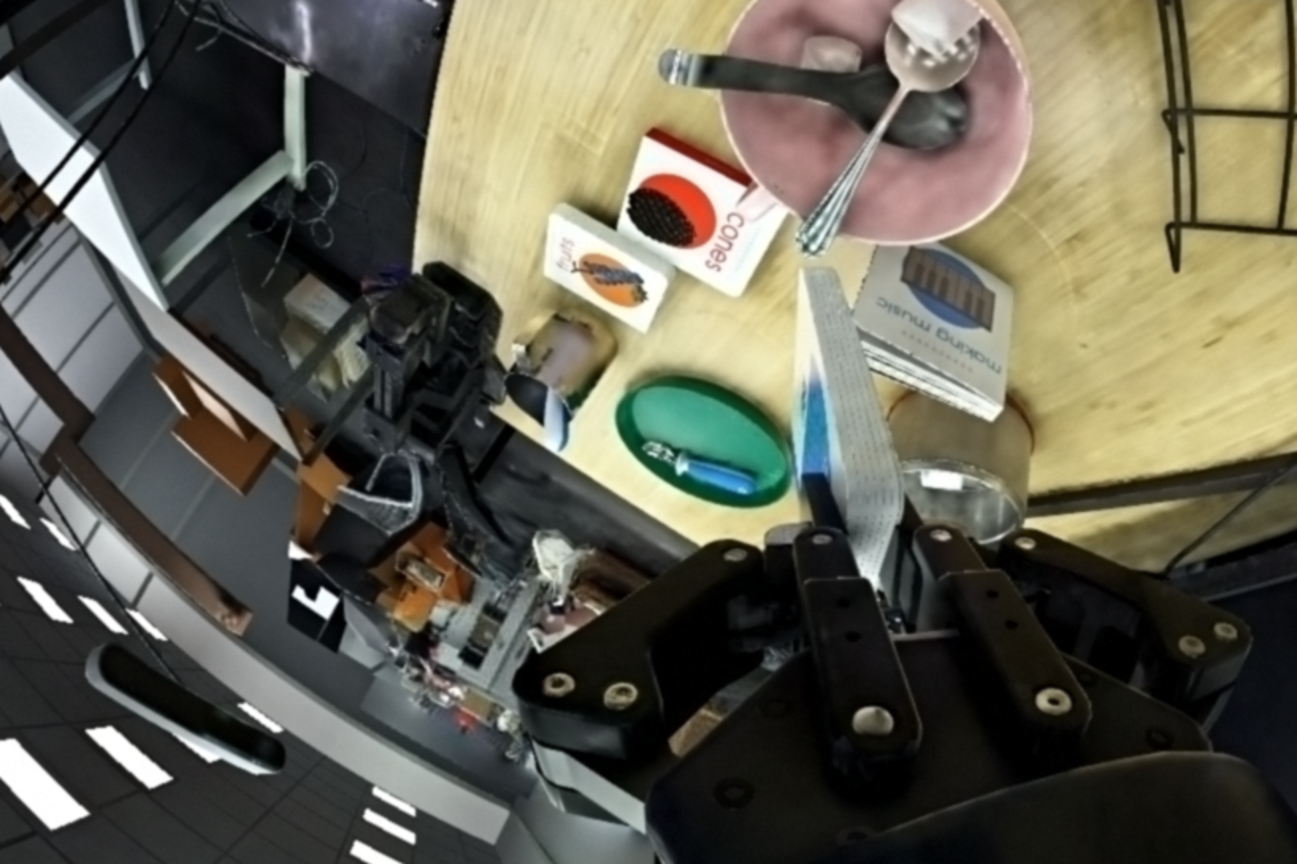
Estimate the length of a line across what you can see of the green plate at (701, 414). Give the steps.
True size ~ 18.3 cm
Edges: (621, 398), (791, 483)
Size in the image = sqrt((791 - 621)**2 + (483 - 398)**2) = 190 px
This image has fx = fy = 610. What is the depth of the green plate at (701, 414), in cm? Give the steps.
Depth = focal length * true size / size in the image = 610 * 18.3 / 190 = 58.8 cm
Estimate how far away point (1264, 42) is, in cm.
15.8
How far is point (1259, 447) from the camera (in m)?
0.33
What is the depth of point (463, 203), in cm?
45.2
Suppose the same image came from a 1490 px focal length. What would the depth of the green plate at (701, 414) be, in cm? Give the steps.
Depth = focal length * true size / size in the image = 1490 * 18.3 / 190 = 143.5 cm
